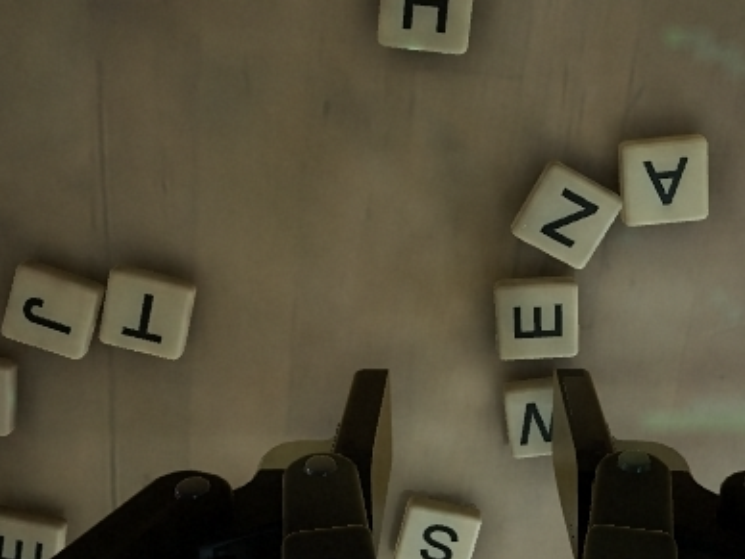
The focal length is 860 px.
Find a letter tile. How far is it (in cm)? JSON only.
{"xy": [671, 179], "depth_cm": 18.9}
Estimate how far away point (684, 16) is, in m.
0.184
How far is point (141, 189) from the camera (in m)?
0.193
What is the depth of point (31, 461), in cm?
21.3
